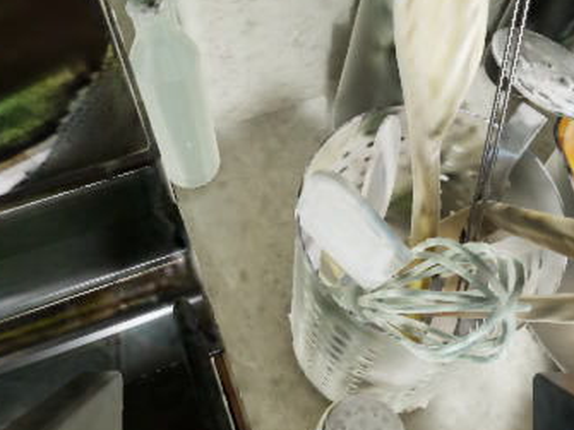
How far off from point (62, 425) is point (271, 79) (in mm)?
408

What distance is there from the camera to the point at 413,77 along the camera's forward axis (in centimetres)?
24.6

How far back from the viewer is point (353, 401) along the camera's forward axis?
0.304 meters

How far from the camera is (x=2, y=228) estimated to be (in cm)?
34.9

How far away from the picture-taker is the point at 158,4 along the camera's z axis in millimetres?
325

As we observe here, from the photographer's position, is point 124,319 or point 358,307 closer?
point 358,307

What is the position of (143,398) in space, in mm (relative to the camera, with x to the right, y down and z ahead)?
(-87, 111, 373)

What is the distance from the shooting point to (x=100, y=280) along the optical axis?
1.234 ft

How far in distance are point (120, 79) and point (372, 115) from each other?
4.73 inches

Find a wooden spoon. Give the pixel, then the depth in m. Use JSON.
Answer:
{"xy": [448, 26], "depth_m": 0.215}

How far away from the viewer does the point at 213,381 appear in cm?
37.4

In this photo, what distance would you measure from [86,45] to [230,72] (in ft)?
0.777

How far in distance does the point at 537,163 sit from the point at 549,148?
24.1 centimetres

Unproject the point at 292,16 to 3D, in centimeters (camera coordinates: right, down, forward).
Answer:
(0.4, -13.8, 41.7)

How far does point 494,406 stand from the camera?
40.2cm

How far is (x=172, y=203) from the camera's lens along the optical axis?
0.393 m

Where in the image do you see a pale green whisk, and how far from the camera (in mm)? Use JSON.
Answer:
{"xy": [355, 298], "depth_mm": 298}

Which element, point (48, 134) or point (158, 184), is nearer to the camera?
point (48, 134)

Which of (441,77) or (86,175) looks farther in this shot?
(86,175)
